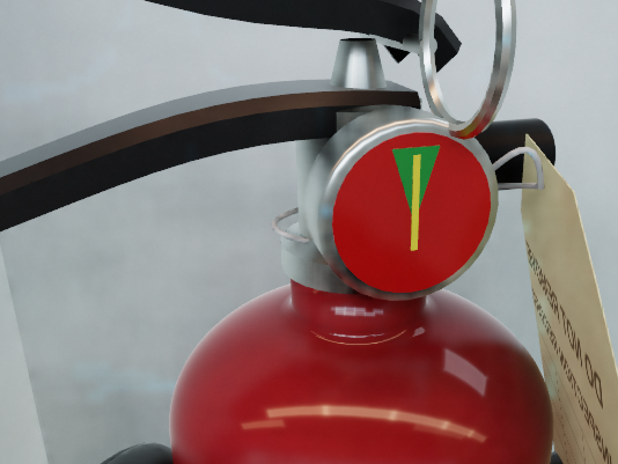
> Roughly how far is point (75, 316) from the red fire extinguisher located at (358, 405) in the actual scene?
0.170m
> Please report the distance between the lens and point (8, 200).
0.099m
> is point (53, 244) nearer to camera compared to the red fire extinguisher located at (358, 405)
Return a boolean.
false
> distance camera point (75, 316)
0.248m
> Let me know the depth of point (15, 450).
0.253m
